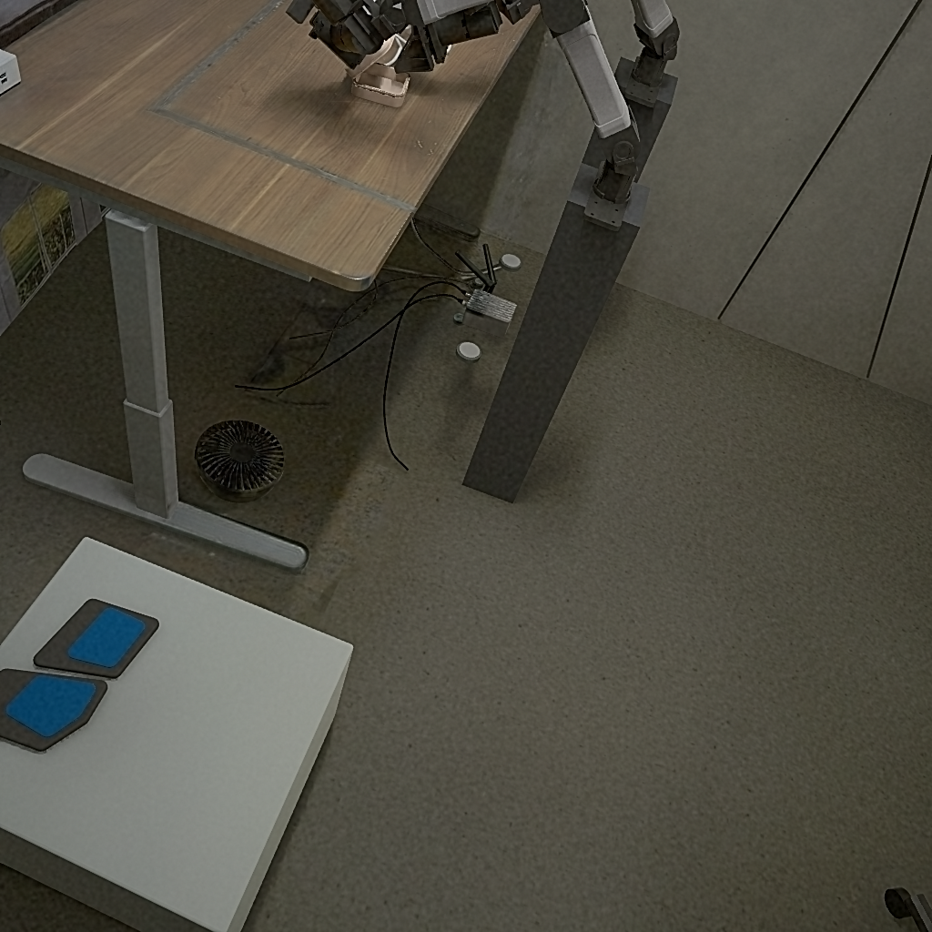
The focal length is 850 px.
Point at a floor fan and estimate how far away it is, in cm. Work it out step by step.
Pixel: (250, 473)
Endpoints: (208, 428), (270, 490)
Apparent size = √((270 - 208)² + (490 - 428)²) = 88 px
True size ≈ 20.9 cm
Distance from the camera = focal length × true size / apparent size = 850 × 20.9 / 88 = 201.9 cm
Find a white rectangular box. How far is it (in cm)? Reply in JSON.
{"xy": [79, 822], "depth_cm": 124.6}
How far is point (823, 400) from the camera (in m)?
2.75
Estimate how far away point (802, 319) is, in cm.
277.7
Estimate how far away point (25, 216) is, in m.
1.66
